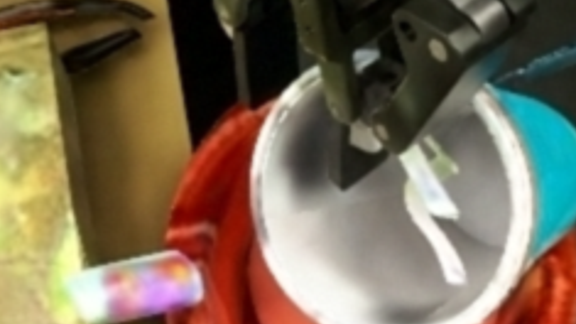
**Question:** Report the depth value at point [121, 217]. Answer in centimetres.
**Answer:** 49 cm

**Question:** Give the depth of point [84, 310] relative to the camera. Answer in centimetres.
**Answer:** 42 cm

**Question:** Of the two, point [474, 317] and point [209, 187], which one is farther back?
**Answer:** point [209, 187]

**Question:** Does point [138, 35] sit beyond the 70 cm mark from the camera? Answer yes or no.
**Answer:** no

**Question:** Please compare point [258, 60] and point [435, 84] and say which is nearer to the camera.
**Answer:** point [435, 84]

